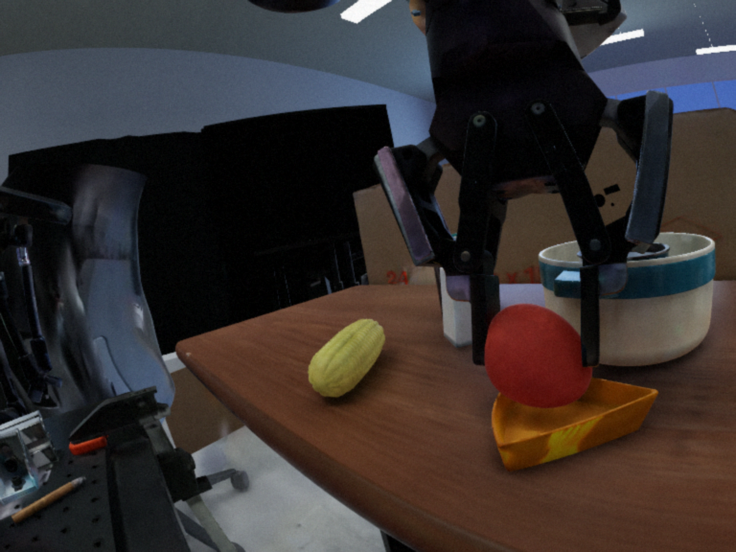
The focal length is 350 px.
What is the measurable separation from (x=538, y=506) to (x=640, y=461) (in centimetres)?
4.5

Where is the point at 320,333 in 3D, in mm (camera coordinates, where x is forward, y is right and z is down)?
(360, -50, 61)

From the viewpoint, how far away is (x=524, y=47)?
0.360ft

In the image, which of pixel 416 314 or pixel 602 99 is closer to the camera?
pixel 602 99

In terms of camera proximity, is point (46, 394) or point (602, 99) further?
point (46, 394)

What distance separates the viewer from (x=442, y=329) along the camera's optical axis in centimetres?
30.2

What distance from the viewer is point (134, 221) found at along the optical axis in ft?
2.337

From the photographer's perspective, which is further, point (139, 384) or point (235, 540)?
point (235, 540)

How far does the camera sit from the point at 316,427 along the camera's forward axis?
174mm

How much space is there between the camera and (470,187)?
0.433 ft

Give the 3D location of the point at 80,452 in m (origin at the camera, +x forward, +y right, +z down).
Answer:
(0.200, -0.245, 0.151)

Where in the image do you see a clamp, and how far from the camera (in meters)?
(139, 401), 0.245 meters

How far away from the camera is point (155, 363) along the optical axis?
2.614ft

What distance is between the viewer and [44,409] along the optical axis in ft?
1.362

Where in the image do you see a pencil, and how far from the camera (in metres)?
[54, 494], 0.138 metres

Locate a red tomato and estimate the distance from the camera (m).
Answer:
(546, 354), 0.113 m

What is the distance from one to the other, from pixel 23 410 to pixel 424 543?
52.2 centimetres

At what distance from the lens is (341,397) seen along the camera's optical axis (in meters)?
0.207

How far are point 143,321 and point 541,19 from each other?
962mm

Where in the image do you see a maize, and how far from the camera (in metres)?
[341, 360], 0.200 metres

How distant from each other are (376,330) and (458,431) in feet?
0.373
